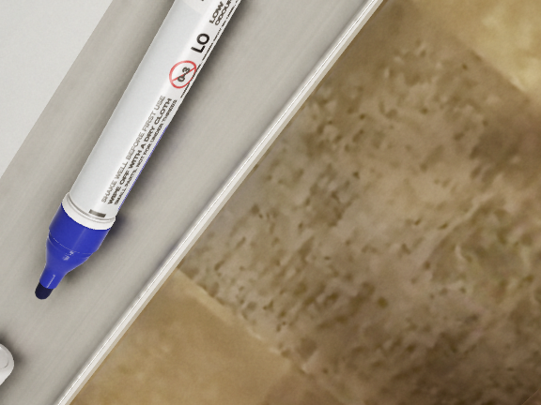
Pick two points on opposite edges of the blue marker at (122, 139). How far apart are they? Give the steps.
Actual span ~ 1.4 cm
Edges: (103, 129), (150, 155)
Span in the image = sqrt((150 - 103)**2 + (155 - 129)**2) = 54 px
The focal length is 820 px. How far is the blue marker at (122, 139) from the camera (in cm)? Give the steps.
Distance = focal length * actual span / span in the image = 820 * 1.4 / 54 = 21.3 cm
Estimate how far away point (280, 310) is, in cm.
116.8
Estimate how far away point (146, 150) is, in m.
0.224
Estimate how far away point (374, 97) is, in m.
1.054
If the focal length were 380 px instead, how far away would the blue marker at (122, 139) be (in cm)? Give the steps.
Distance = focal length * actual span / span in the image = 380 * 1.4 / 54 = 9.9 cm
